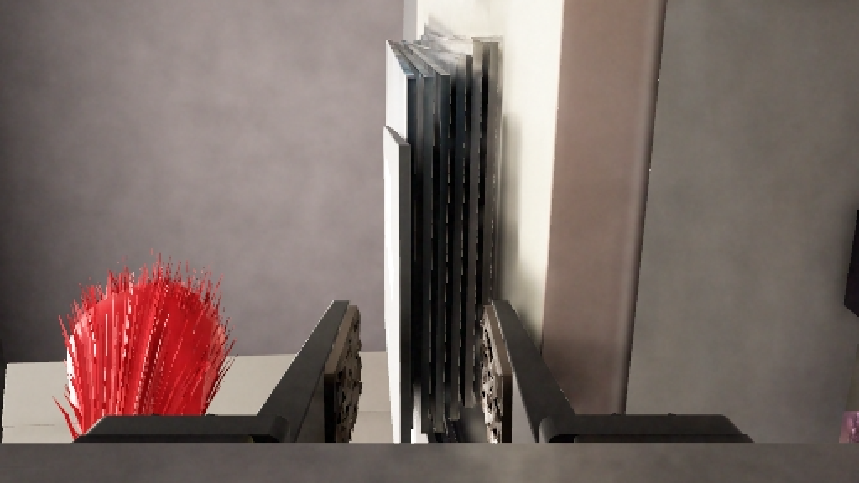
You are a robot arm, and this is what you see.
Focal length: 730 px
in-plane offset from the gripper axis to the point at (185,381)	left: 12.8 cm and down: 8.8 cm
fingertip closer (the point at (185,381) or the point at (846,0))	the point at (185,381)
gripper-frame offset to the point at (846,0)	right: 25.3 cm, up: 11.8 cm and forward: 28.5 cm
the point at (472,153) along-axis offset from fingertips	2.8 cm
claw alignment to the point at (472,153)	right: 1.4 cm and up: 4.7 cm
